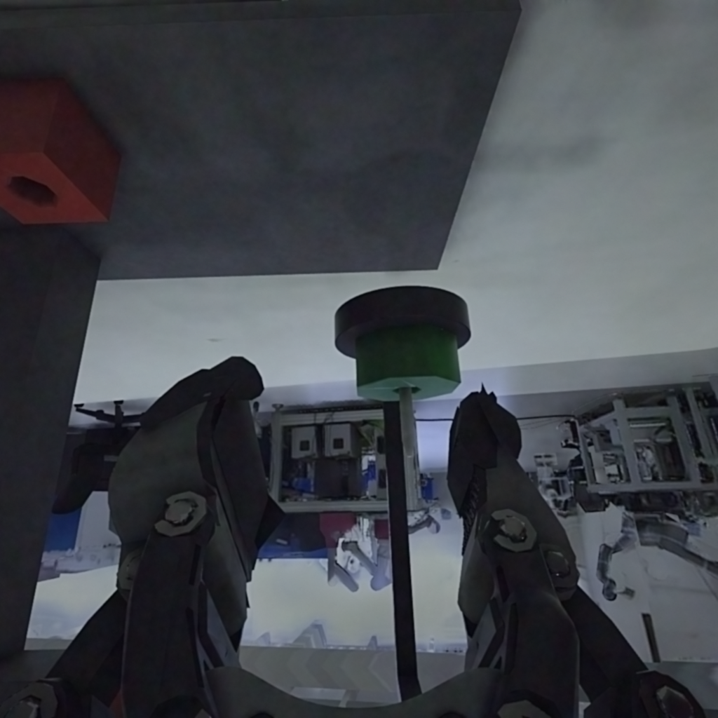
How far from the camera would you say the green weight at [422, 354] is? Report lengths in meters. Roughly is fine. 0.14m
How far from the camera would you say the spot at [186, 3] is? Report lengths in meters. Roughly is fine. 0.12m
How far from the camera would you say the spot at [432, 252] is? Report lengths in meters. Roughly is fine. 0.23m
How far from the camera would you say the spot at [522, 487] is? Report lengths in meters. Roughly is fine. 0.10m
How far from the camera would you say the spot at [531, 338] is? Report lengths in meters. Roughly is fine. 0.39m
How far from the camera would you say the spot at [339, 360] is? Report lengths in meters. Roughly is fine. 0.44m
